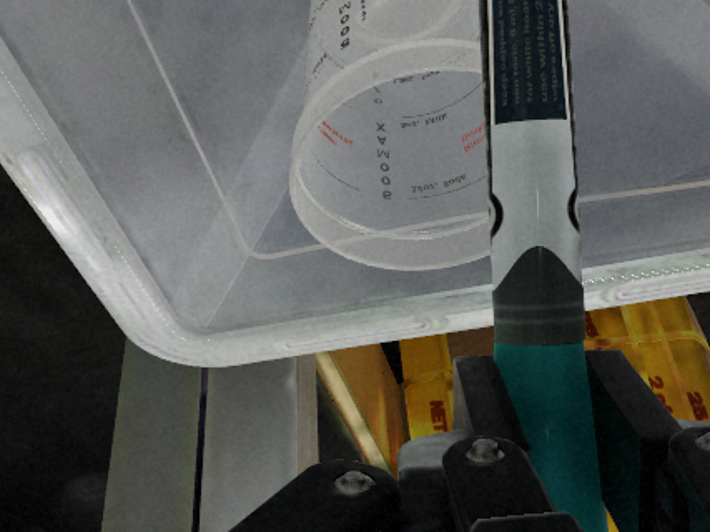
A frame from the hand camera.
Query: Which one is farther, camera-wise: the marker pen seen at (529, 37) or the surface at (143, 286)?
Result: surface at (143, 286)
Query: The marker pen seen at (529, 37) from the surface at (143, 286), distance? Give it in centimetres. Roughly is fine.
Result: 37
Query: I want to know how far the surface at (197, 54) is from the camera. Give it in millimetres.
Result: 384
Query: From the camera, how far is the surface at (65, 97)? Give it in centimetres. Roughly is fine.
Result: 40
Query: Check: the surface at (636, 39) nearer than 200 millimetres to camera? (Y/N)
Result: N
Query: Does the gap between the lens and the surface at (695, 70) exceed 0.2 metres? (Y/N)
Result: Y
